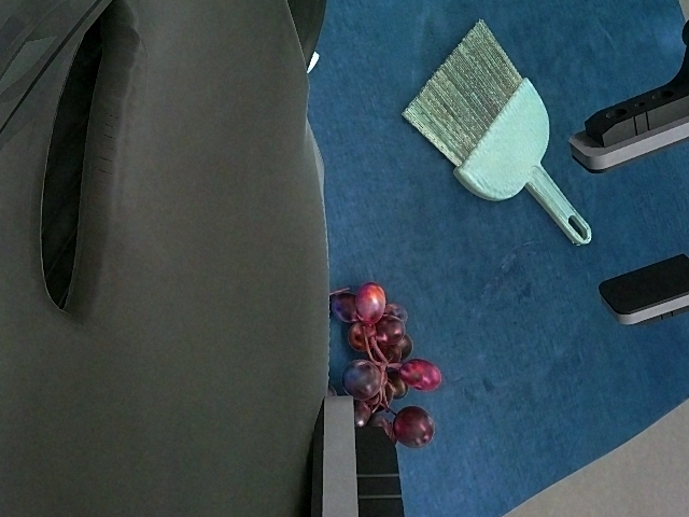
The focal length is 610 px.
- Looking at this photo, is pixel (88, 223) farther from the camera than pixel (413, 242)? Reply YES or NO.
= NO.
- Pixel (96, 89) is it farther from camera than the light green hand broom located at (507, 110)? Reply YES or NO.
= NO.
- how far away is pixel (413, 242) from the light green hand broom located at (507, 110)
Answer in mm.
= 141
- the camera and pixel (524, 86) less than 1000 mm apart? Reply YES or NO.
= YES.
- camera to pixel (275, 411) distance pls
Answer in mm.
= 92
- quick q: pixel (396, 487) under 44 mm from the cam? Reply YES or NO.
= NO.
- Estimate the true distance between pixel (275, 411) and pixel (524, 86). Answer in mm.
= 450
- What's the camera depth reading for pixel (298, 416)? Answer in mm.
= 96
